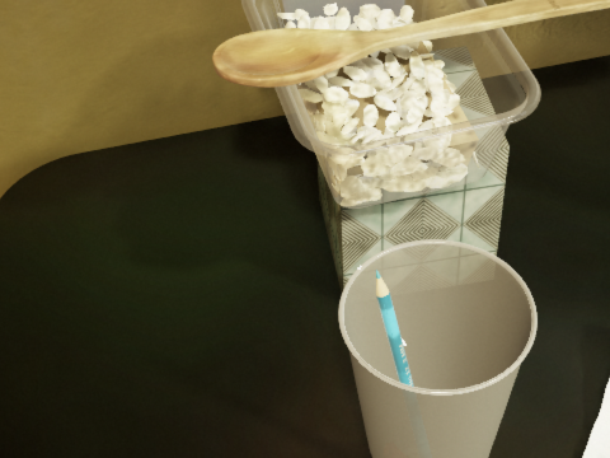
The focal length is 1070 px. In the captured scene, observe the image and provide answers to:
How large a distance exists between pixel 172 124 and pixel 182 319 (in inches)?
7.81

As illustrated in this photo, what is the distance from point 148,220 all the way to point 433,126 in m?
0.282

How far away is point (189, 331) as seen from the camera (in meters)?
0.757

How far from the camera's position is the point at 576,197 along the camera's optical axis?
82.8 centimetres

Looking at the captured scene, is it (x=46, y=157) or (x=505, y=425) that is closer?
(x=505, y=425)

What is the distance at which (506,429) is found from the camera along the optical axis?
689 mm

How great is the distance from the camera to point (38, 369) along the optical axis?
2.429 feet

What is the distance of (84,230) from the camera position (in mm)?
829

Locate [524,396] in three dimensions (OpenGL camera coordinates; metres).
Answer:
(0.145, -0.111, -0.706)

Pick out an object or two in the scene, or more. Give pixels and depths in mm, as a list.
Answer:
- wooden spoon [272,60]: 630 mm
- blue coloured pencil [389,318]: 574 mm

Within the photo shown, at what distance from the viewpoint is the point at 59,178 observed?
870mm

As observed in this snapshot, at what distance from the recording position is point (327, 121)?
0.651m

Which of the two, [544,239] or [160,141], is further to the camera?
[160,141]

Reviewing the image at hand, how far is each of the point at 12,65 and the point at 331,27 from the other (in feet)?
0.849

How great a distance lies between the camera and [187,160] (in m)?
0.877

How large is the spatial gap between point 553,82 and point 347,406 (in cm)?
37.7

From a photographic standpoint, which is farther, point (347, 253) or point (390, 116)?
point (347, 253)

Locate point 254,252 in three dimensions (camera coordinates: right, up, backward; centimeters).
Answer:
(-3.8, -1.8, -80.5)
